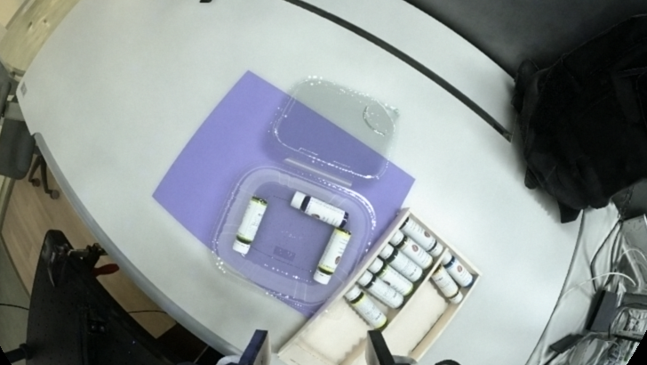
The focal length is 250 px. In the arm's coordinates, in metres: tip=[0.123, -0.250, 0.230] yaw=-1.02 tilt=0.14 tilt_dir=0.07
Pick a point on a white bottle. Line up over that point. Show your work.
White bottle: at (444, 283)
Going straight down, the gripper lands at: (309, 272)
Error right in the picture ~ 0.200 m
Error up in the picture ~ -0.028 m
Picture right, in the arm's axes = (cos(yaw), sin(yaw)) = (cos(-1.02), sin(-1.02)) = (0.523, -0.852)
Picture up, in the arm's axes = (-sin(yaw), cos(yaw)) = (0.852, 0.523)
Move = error right * picture right + error up * picture up = 0.200 * (0.523, -0.852) + (-0.028) * (0.852, 0.523) = (0.081, -0.185) m
Target = tip + move = (0.123, -0.250) + (0.081, -0.185) = (0.204, -0.435) m
Length of the move = sqrt(0.081**2 + (-0.185)**2) = 0.202 m
Lined up before moving (within 0.02 m)? 0.202 >= 0.02, so no
